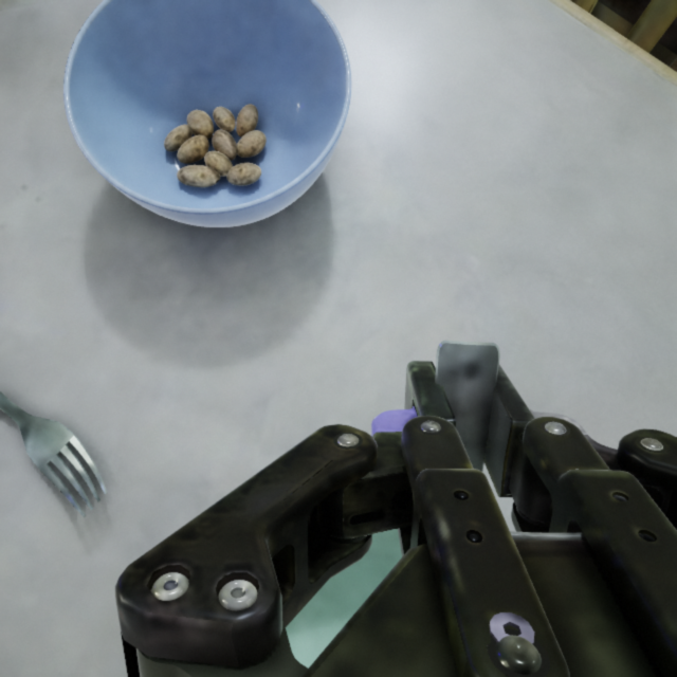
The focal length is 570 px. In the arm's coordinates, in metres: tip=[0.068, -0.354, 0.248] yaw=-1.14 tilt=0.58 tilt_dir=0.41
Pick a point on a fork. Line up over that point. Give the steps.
Fork: pixel (42, 446)
Going straight down, the gripper lands at: (385, 422)
Error right in the image: about -0.198 m
Error up in the image: about -0.019 m
Image right, in the arm's axes = (cos(yaw), sin(yaw)) = (cos(-1.14), sin(-1.14)) = (0.418, -0.909)
Image up, in the arm's axes = (-sin(yaw), cos(yaw)) = (0.909, 0.418)
Move = error right * image right + error up * image up = -0.198 * (0.418, -0.909) + (-0.019) * (0.909, 0.418) = (-0.100, 0.172) m
Target = tip + move = (0.068, -0.354) + (-0.100, 0.172) = (-0.032, -0.182) m
Length of the move = sqrt((-0.100)^2 + 0.172^2) = 0.199 m
Lined up before the move (within 0.02 m)? 0.199 >= 0.02, so no
